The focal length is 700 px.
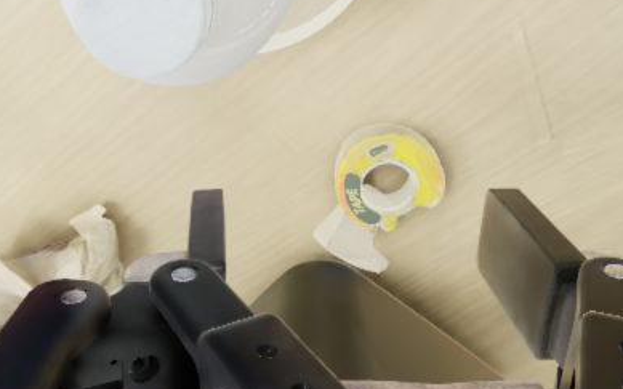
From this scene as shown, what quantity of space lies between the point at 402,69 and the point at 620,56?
9.8cm

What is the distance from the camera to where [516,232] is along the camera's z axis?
153 mm

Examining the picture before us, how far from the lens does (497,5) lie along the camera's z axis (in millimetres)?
328

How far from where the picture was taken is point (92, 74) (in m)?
0.338

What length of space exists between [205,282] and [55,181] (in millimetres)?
280

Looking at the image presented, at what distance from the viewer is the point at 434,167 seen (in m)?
0.350

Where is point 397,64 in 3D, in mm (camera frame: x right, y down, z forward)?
(40, -62, 340)

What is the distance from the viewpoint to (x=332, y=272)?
37.1cm

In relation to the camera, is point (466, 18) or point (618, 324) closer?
point (618, 324)

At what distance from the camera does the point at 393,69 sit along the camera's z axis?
0.341 metres

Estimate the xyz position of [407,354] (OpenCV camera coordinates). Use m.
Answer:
(0.045, 0.077, 0.348)

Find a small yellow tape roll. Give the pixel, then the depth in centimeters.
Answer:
(431, 184), 35.5 centimeters

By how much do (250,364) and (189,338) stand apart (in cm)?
1.6

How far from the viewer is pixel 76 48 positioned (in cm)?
33.1

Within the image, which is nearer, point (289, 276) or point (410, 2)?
point (410, 2)

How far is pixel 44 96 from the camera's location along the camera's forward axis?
343 millimetres

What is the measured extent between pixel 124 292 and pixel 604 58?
0.288 m

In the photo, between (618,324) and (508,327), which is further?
(508,327)
